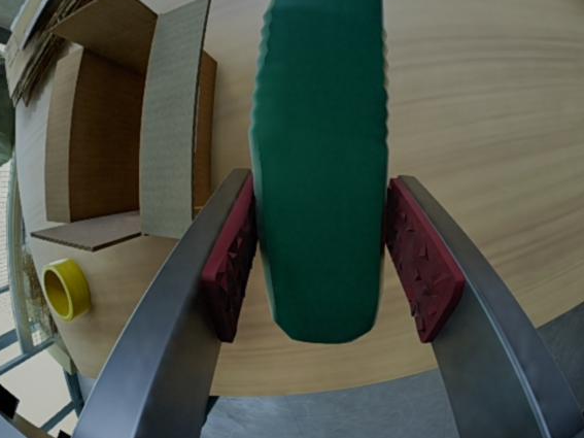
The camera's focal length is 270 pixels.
Relative to the camera, the green utility knife @ column 338, row 100 sits at a depth of 5 cm.
The surface at column 111, row 85 lies at roughly 21 cm from the camera.
The grey wire mesh rack @ column 16, row 270 sits 60 cm from the camera.
The estimated distance from the grey wire mesh rack @ column 16, row 270 to the green utility knife @ column 338, row 100 is 115 cm.
The direct distance between the surface at column 96, row 200 and the surface at column 437, row 419 works out to 170 cm.
